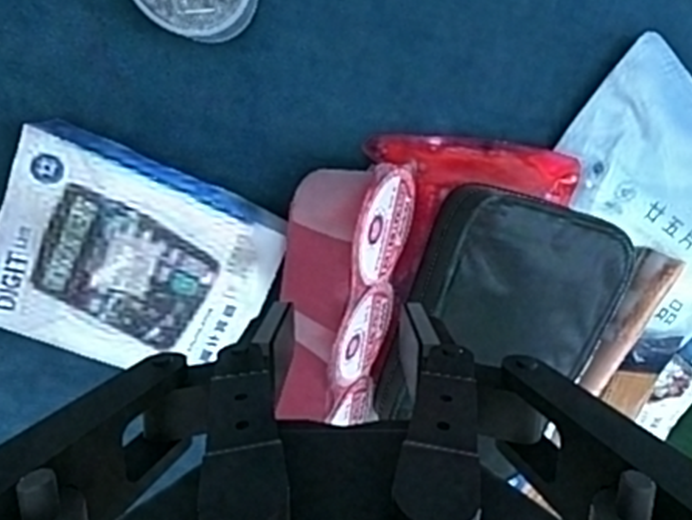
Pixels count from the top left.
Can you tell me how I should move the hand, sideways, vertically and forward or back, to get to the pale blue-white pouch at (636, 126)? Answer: 195mm right, then 82mm up, then 144mm forward
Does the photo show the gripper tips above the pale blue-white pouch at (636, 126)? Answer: no
